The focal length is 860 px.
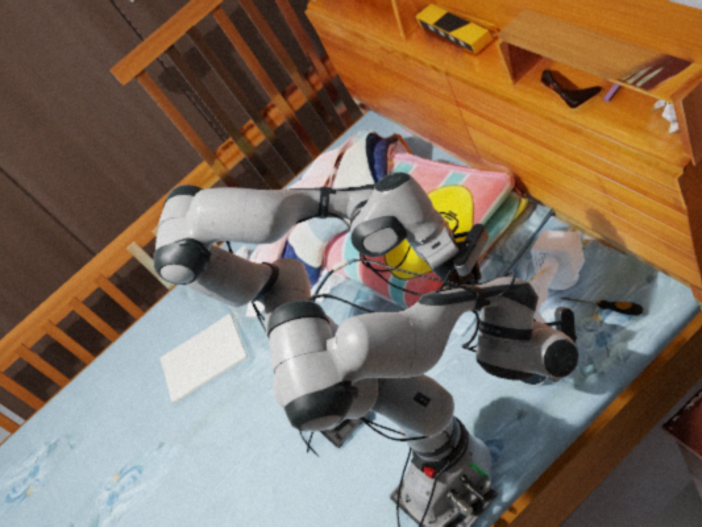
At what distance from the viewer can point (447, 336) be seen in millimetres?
1437

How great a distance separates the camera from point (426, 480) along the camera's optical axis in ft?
5.947

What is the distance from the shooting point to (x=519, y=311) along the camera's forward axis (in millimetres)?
1533

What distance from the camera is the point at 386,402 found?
163.0 cm

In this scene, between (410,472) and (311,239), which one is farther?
(311,239)

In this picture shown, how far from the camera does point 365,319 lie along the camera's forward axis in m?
1.370

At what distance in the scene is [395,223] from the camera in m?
1.679

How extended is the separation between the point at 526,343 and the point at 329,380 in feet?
1.344

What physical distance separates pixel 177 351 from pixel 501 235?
1.065m

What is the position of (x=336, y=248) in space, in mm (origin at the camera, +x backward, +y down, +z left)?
(-2428, -43, 41)

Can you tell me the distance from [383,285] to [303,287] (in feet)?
1.261

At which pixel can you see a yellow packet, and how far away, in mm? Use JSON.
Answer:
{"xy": [477, 36], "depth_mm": 2123}

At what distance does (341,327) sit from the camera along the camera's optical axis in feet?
4.522

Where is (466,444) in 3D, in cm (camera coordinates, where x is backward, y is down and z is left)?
(-179.5, 38.2, -24.4)

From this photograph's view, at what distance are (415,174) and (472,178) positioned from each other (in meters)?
0.201

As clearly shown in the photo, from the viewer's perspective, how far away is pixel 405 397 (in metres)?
1.600

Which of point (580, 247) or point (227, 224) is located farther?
point (580, 247)
